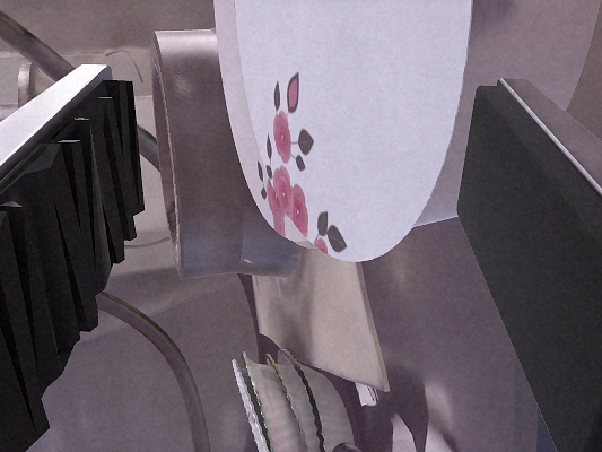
how much farther is the surface at (490, 66) compared to the surface at (473, 151)
In cm, please. Digits only. 11.1
i need the depth for the surface at (497, 46)
In cm, please. Digits only. 19.0
Estimate how far from the lens the surface at (98, 284) is. In cm, please. Digits only. 7.3
Of the surface at (549, 202) and the surface at (157, 52), which has the smaller depth? surface at (549, 202)
Give the depth of the surface at (45, 127) relative to the camera. In cm, please. Digits only. 6.3
